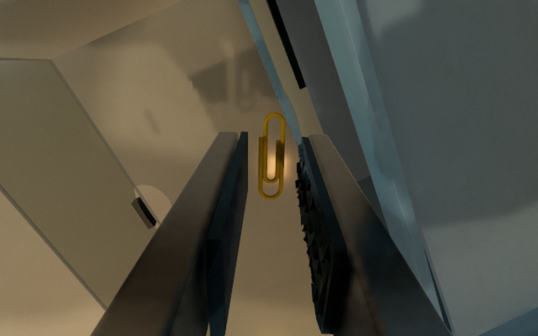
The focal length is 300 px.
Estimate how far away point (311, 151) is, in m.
0.078
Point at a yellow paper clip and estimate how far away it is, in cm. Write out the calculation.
Pixel: (262, 153)
Endpoints: (269, 199), (273, 112)
Size in the image = √((273 - 269)² + (199 - 112)²) = 87 px
Physical size ≈ 2.9 cm
Depth = focal length × physical size / size in the image = 300 × 2.9 / 87 = 10.0 cm
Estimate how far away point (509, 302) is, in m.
0.069
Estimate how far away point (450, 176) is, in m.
0.056
